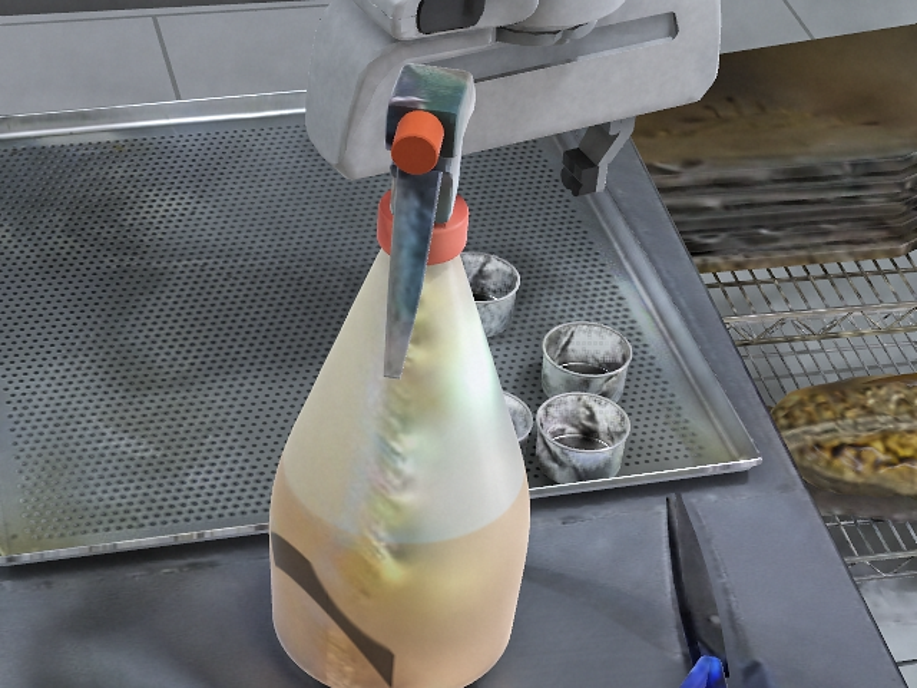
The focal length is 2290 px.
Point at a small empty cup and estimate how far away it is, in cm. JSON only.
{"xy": [583, 429], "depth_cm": 106.0}
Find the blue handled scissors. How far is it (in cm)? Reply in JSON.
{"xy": [708, 660], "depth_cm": 94.2}
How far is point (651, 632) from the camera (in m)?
0.966
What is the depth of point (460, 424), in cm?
85.8
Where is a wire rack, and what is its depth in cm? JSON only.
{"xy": [877, 432], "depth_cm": 225.9}
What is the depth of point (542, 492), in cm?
101.5
